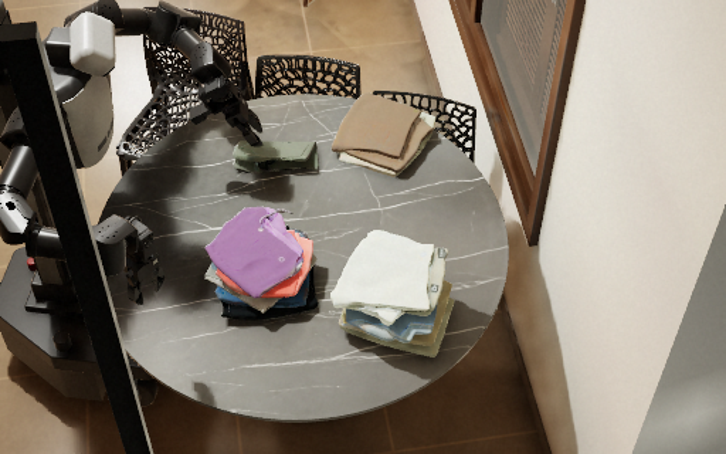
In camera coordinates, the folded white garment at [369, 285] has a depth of 3.2 metres.
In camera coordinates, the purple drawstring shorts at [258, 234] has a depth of 3.4 metres.
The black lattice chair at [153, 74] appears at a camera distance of 4.4 metres.
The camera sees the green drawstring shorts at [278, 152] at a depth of 3.7 metres.
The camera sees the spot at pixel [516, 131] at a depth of 3.8 metres.
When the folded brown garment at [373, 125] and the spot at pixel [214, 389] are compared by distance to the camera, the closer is the spot at pixel [214, 389].
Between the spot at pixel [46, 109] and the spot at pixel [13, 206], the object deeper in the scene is the spot at pixel [13, 206].
